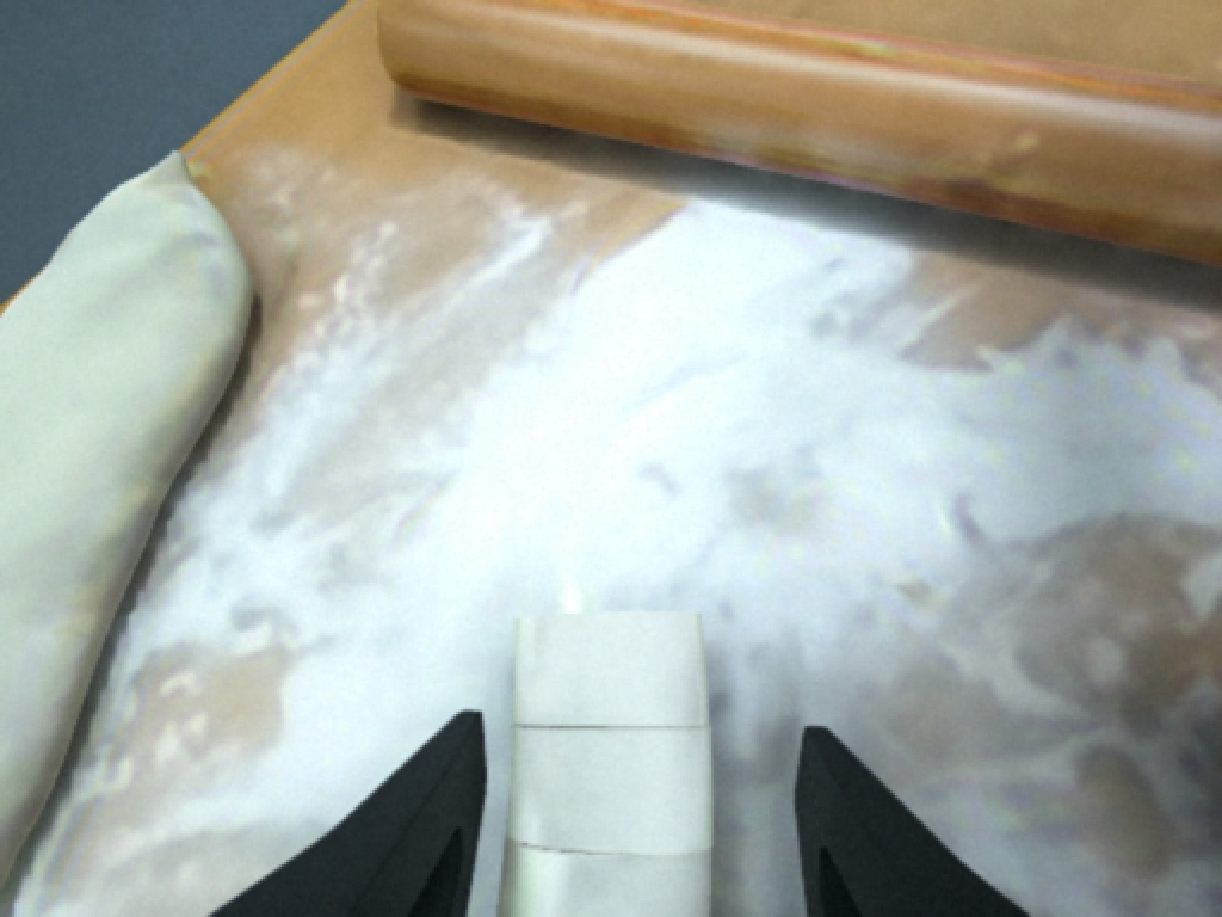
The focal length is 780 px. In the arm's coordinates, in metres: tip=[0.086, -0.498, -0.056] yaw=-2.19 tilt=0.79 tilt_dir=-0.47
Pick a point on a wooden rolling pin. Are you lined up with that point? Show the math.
Wooden rolling pin: pixel (943, 94)
Going straight down, the gripper lands at: (651, 752)
Offset right in the image ≈ 0.048 m
Offset up in the image ≈ 0.100 m
Image right, in the arm's axes = (cos(yaw), sin(yaw)) = (cos(-2.19), sin(-2.19)) = (-0.580, -0.814)
Image up, in the arm's axes = (-sin(yaw), cos(yaw)) = (0.814, -0.580)
Move = offset right × image right + offset up × image up = 0.048 × (-0.580, -0.814) + 0.100 × (0.814, -0.580) = (0.054, -0.097) m
Target = tip + move = (0.086, -0.498) + (0.054, -0.097) = (0.140, -0.595) m
Distance to move = √(0.054² + (-0.097)²) = 0.111 m
Lined up (within 0.02 m)? 0.111 ≥ 0.02, so no
